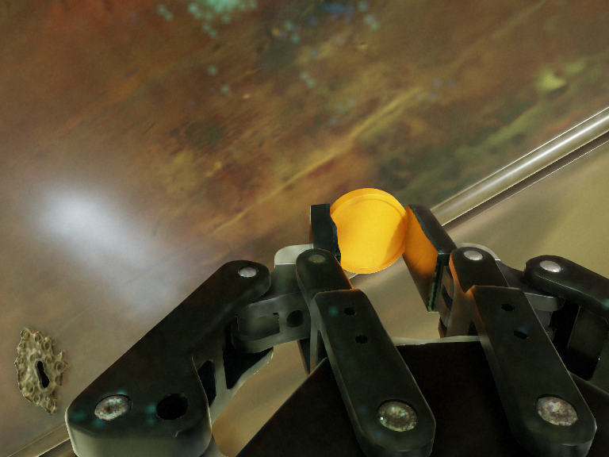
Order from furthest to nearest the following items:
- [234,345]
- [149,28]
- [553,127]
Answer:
[149,28] → [553,127] → [234,345]

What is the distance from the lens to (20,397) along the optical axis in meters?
0.293

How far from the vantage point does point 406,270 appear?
25.8cm

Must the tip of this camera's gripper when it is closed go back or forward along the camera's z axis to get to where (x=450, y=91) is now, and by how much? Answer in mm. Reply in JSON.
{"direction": "forward", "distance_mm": 83}

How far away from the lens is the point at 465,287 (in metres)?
0.113

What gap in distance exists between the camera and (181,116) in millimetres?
301

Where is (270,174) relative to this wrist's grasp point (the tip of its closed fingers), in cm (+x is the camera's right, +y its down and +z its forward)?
(-4.2, -3.2, 10.3)

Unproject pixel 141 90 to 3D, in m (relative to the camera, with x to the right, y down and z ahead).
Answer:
(-0.109, -0.092, 0.314)

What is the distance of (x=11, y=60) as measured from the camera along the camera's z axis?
13.90 inches

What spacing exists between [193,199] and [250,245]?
0.049 metres

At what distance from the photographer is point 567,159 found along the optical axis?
0.242 metres

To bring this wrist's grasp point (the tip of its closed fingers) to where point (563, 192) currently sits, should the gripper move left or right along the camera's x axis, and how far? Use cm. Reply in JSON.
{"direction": "right", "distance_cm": 11.4}

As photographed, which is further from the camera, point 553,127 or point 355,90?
point 355,90

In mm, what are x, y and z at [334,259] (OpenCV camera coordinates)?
(8, 8, 124)

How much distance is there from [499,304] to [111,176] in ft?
0.889

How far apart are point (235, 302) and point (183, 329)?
1.4cm

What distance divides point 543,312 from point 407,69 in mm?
180

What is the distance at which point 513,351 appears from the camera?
0.283ft

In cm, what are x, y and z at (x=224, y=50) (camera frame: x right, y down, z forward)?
(-5.1, -11.4, 30.2)

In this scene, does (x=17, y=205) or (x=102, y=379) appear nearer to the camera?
(x=102, y=379)

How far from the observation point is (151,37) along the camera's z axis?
320 millimetres

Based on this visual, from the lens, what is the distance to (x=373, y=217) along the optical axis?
0.545ft

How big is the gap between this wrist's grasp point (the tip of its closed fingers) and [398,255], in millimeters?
15

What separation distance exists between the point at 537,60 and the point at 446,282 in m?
0.173

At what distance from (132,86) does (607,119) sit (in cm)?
28.2

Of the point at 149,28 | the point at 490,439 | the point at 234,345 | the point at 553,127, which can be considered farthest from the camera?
the point at 149,28

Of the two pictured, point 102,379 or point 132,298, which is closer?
point 102,379
